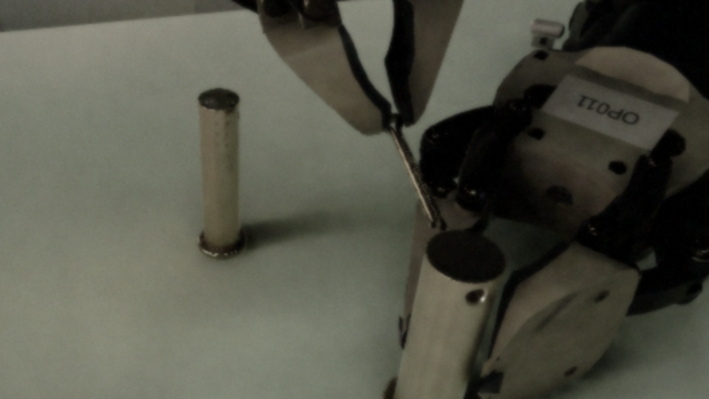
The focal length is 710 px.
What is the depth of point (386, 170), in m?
0.306
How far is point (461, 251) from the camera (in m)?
0.175
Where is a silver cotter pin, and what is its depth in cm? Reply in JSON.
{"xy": [429, 214], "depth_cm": 19.0}
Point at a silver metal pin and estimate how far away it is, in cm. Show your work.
Pixel: (431, 350)
Endpoints: (408, 330), (479, 346)
Span in pixels = sqrt((479 - 408)^2 + (346 - 330)^2) = 73 px
Real span ≈ 1.8 cm
Distance from the camera = focal length * real span / span in pixels = 710 * 1.8 / 73 = 17.5 cm
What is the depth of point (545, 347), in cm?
19.2
